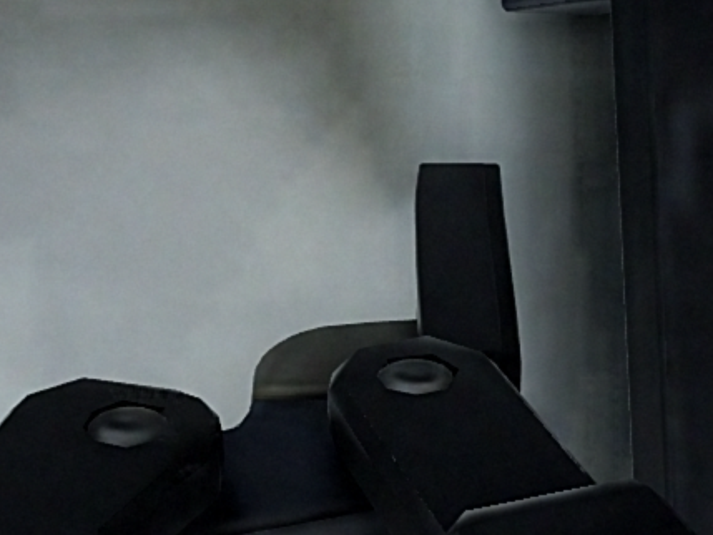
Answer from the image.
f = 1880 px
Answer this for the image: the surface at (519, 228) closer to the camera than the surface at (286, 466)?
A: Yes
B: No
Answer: B: No
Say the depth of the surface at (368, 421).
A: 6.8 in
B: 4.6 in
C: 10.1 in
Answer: B: 4.6 in
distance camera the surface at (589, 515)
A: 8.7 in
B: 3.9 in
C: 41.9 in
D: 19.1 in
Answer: B: 3.9 in
